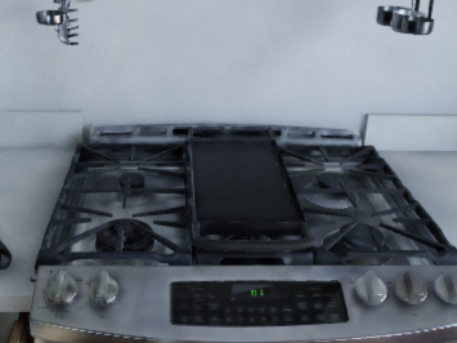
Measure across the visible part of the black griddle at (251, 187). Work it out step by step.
Actual span ≈ 21.8 cm
Endpoints: (190, 191), (293, 186)
Apparent span = √((293 - 190)² + (191 - 186)²) = 103 px
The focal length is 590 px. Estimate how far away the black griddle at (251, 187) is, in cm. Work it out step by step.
Depth = focal length × actual span / apparent span = 590 × 21.8 / 103 = 124.9 cm
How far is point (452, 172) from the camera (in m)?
1.511
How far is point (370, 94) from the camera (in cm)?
158.1
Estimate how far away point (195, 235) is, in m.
1.053
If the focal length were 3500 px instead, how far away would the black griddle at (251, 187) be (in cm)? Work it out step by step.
Depth = focal length × actual span / apparent span = 3500 × 21.8 / 103 = 740.8 cm
